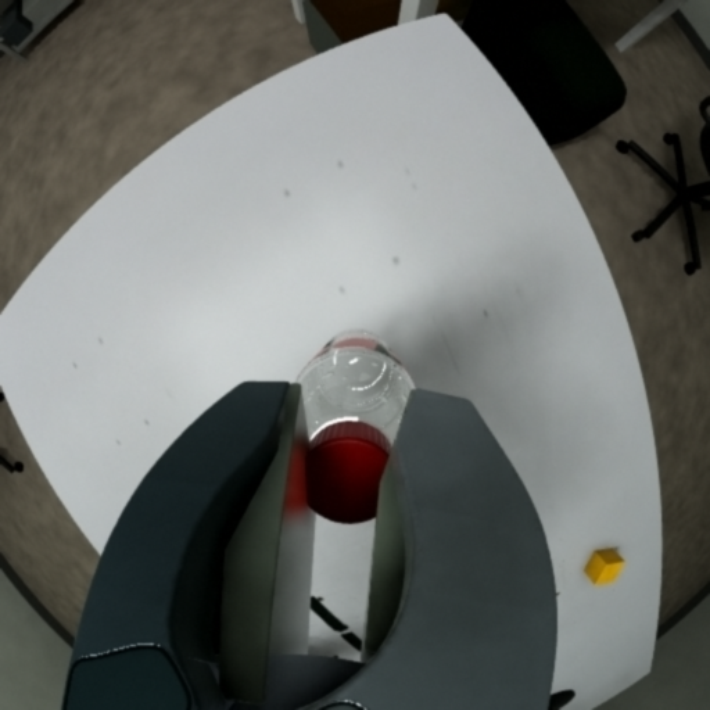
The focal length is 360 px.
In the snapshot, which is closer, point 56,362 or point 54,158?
point 56,362

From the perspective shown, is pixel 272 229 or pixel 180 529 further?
pixel 272 229

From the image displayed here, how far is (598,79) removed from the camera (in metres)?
0.584

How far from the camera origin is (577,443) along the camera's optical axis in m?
0.356

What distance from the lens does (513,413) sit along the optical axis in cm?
35.0

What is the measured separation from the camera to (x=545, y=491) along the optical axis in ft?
1.200

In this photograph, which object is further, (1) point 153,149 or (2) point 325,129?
(1) point 153,149

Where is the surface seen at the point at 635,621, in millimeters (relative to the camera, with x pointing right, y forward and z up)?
(589, 426, -559)

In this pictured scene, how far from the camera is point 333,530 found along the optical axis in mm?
372

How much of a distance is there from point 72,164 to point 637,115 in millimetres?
2375

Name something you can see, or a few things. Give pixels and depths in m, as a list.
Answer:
- yellow cube (602, 566): 0.353 m

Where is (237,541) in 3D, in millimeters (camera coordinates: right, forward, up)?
(-23, 60, -36)

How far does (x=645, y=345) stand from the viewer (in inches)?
42.91

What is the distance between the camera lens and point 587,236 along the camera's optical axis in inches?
12.58

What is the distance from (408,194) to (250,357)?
221 millimetres

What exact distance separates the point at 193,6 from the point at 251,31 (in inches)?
15.31

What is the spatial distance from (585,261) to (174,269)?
439 mm

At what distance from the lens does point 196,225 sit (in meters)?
0.321
